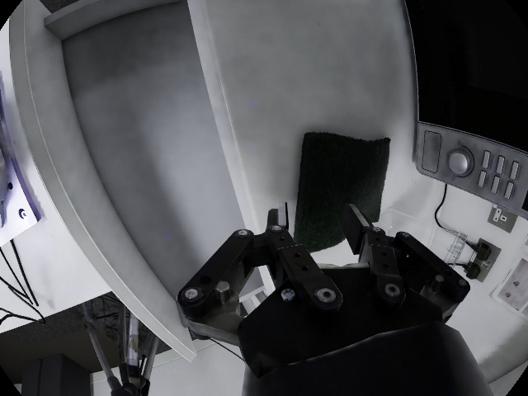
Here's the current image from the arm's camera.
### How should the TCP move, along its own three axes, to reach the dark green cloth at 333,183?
Right by 2.3 cm; up by 1.3 cm; forward by 3.5 cm

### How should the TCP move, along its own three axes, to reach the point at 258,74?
Left by 4.4 cm; up by 10.3 cm; forward by 1.3 cm

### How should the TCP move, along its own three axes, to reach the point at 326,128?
Right by 1.5 cm; up by 6.2 cm; forward by 4.8 cm

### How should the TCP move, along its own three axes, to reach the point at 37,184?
Left by 38.0 cm; up by 1.8 cm; forward by 1.8 cm

